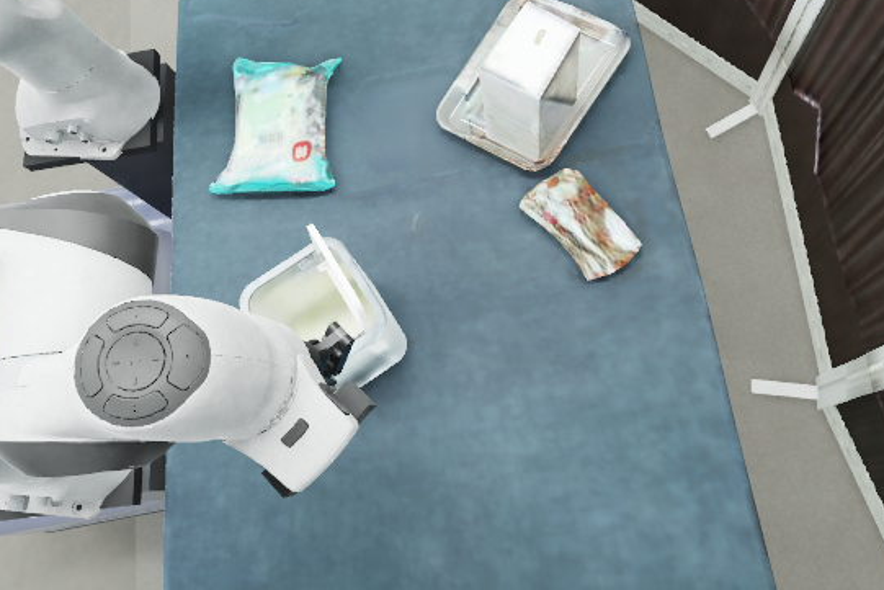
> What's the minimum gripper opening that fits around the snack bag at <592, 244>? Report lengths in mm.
80mm
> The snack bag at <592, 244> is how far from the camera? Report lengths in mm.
978mm
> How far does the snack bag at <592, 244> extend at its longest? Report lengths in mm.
153mm
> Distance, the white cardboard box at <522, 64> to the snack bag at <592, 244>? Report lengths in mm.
250mm
